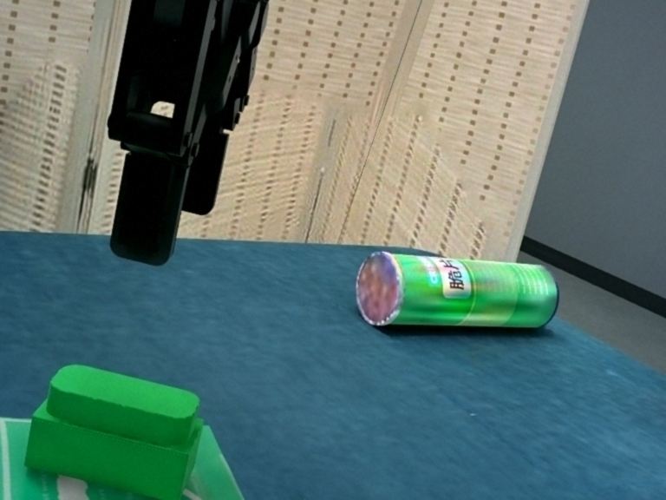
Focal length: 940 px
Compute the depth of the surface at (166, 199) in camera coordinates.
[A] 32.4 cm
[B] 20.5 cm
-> [A]
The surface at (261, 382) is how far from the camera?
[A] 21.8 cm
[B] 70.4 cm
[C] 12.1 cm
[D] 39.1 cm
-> [B]
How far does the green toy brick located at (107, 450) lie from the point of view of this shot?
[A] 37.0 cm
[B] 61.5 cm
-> [A]
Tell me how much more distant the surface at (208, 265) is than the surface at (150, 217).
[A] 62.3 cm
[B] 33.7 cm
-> [A]
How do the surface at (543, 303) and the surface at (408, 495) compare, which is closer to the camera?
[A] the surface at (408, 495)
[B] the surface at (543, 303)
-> [A]
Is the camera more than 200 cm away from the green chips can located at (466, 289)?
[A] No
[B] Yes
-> [A]
